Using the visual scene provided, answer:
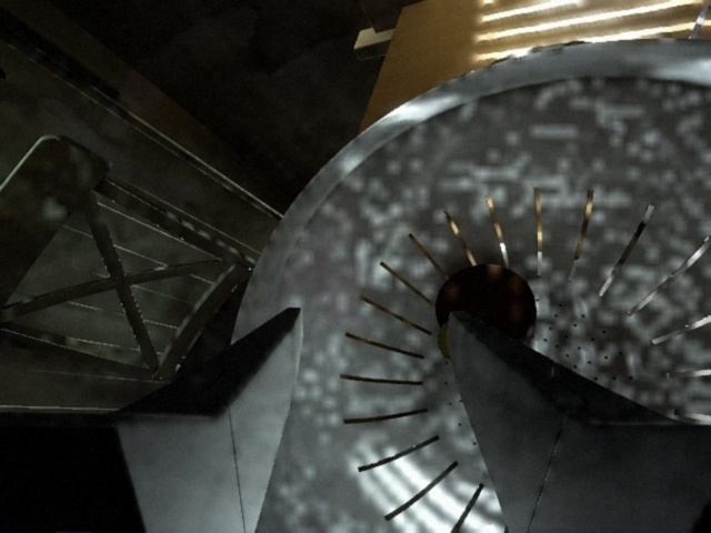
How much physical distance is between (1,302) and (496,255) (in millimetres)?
793

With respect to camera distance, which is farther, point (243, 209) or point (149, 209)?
point (243, 209)

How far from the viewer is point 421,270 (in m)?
0.275

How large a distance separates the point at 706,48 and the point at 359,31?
573 millimetres

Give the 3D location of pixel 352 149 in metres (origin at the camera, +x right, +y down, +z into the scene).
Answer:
(-0.002, -0.064, 0.200)

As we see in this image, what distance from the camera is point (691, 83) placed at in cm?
12.7

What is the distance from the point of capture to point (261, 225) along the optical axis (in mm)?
1284

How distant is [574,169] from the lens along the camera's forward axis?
0.191 meters

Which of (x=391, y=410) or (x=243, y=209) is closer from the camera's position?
(x=391, y=410)

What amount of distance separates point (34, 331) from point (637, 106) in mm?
911

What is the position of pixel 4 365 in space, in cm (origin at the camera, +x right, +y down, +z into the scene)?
(-73.0, 20.7, 75.9)

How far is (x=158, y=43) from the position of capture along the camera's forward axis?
2.536ft

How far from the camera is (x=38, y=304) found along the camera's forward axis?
2.178 ft

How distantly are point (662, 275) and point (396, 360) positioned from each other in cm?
17.1

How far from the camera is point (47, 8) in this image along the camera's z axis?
2.444ft

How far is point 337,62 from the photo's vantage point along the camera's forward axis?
26.59 inches

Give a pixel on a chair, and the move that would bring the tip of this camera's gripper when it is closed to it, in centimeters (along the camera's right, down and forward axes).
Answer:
(68, 184), offset (-47.8, -15.2, 48.9)
